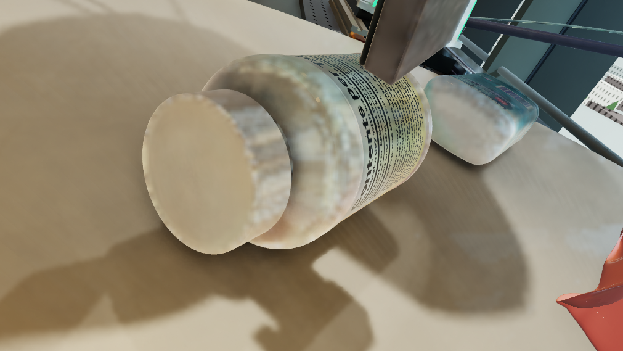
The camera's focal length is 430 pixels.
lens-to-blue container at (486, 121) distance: 25.5 centimetres.
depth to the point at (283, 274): 13.0 centimetres.
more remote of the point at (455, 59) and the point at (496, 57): The point at (496, 57).
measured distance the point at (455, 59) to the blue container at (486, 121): 50.9 centimetres.
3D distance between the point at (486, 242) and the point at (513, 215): 4.7 centimetres.
